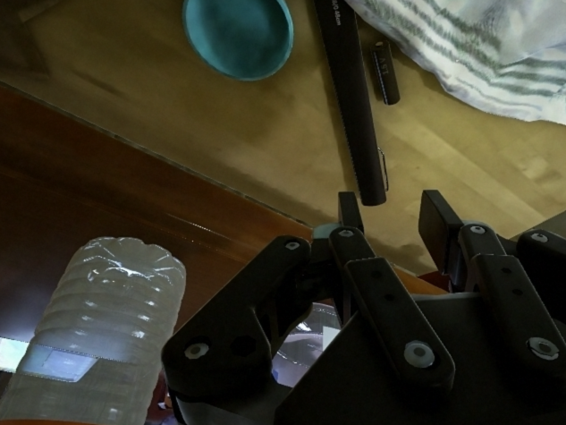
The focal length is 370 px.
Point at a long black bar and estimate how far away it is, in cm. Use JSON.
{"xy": [350, 83], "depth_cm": 29.4}
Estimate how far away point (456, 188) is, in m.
0.410
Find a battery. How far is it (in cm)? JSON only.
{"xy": [391, 86], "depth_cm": 29.8}
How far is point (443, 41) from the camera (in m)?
0.271
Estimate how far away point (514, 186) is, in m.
0.407
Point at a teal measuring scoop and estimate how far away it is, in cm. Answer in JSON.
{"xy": [223, 22], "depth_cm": 27.1}
